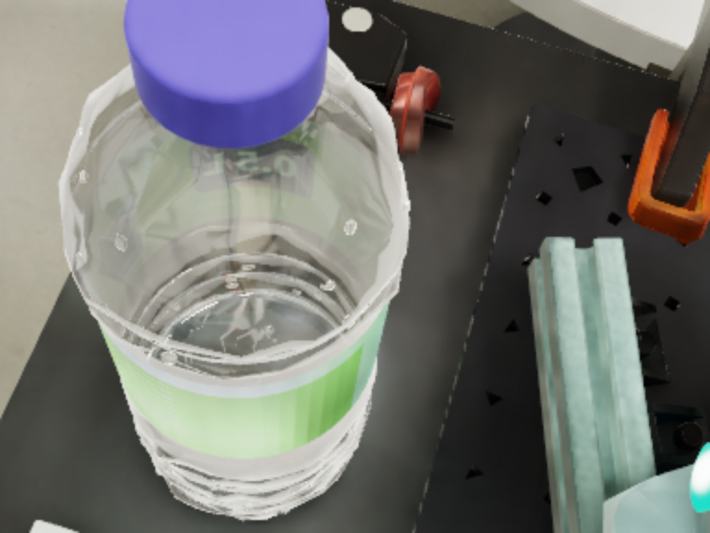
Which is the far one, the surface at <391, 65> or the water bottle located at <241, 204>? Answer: That would be the surface at <391, 65>.
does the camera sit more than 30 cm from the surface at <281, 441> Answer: No
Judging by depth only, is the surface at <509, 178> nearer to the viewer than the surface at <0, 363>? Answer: Yes
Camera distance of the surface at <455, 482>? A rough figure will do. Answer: About 30 cm.
